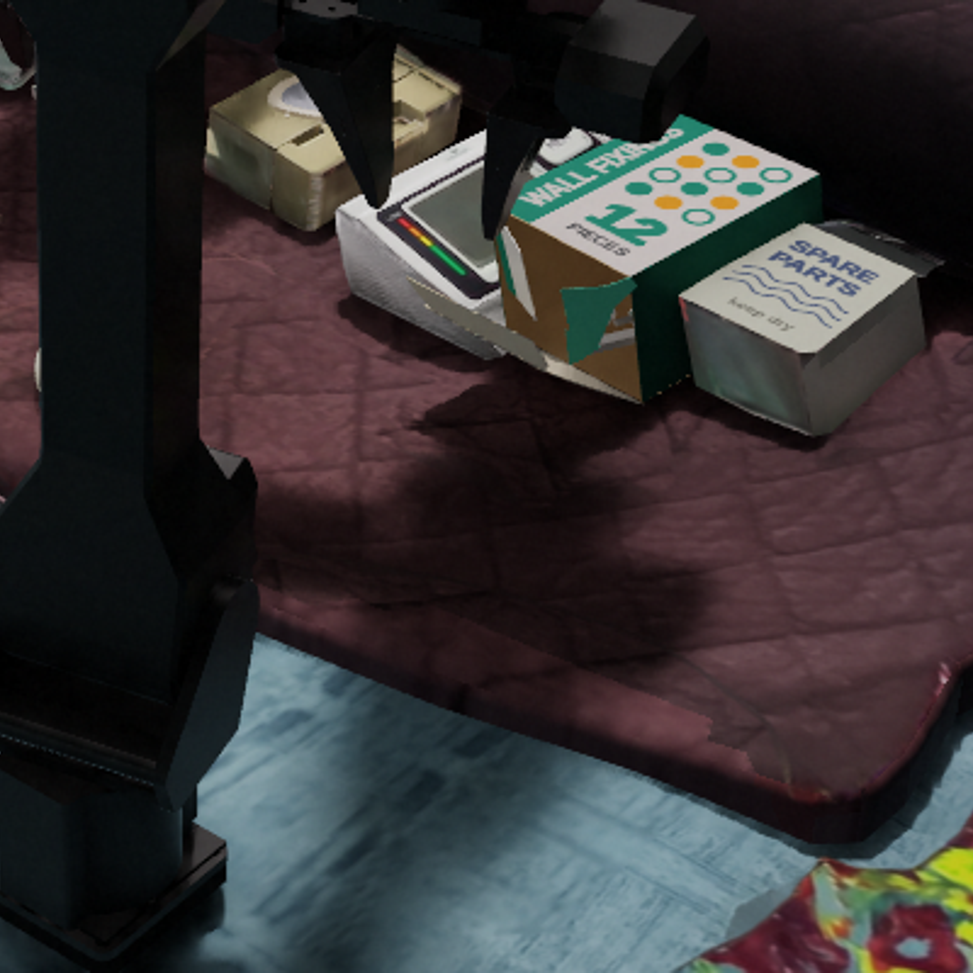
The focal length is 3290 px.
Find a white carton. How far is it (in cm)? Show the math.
Pixel: (857, 319)
Edge pixels: (707, 277), (909, 361)
Apparent size = √((909 − 707)² + (361 − 277)²) = 219 px
Physical size ≈ 9.3 cm
Distance = focal length × physical size / apparent size = 3290 × 9.3 / 219 = 139.7 cm
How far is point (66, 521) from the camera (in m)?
1.02
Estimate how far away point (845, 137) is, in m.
1.39
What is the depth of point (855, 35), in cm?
139.4
